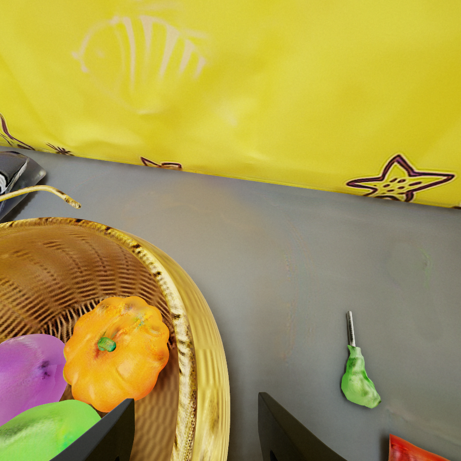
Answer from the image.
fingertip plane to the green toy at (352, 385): 10.8 centimeters.
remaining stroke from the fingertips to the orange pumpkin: 8.5 centimeters.
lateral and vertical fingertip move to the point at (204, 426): Right: 0.3 centimeters and down: 2.3 centimeters.
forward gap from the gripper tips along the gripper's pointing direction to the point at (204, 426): 1.9 centimeters.
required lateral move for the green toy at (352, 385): Right.
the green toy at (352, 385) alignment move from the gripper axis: Right: 12.6 centimeters and down: 7.3 centimeters.
